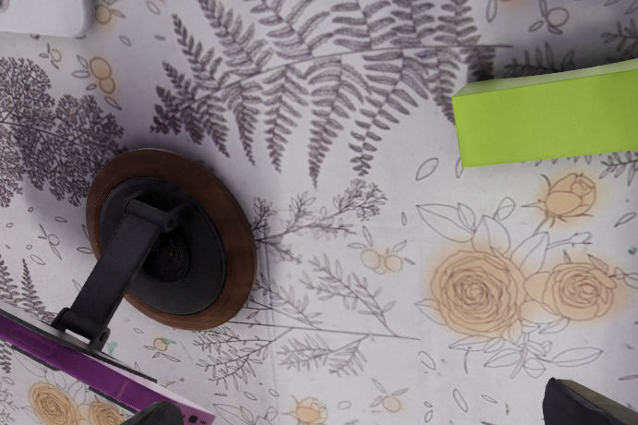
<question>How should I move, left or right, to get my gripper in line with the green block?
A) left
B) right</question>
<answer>B</answer>
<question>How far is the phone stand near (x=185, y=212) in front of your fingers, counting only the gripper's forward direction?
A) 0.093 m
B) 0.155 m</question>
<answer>B</answer>
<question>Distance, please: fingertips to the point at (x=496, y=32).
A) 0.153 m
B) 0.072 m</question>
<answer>A</answer>
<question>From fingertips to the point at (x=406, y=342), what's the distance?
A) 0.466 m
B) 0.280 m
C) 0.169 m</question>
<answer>C</answer>
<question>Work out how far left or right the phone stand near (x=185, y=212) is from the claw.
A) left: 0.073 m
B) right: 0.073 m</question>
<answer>A</answer>
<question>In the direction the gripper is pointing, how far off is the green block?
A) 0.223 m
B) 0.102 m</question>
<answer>B</answer>
